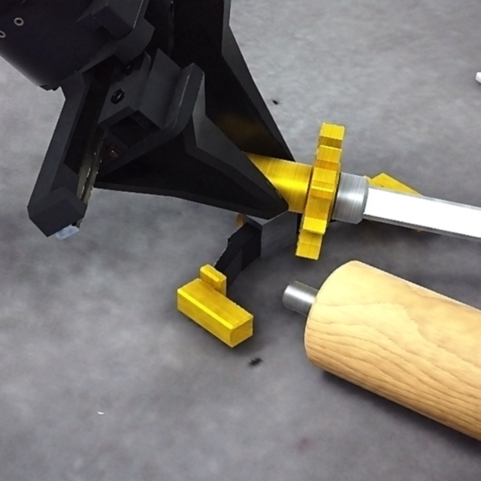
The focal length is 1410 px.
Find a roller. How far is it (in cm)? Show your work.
Position in the image: (440, 355)
Edge pixels: (370, 391), (418, 285)
Apparent span = sqrt((418 - 370)^2 + (391 - 285)^2) = 116 px
Real span: about 3.9 cm
Distance = focal length * real span / apparent span = 1410 * 3.9 / 116 = 47.4 cm
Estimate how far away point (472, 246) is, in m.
0.564
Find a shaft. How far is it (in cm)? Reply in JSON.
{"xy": [306, 186], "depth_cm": 50.9}
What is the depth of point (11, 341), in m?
0.511
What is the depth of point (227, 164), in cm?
48.2
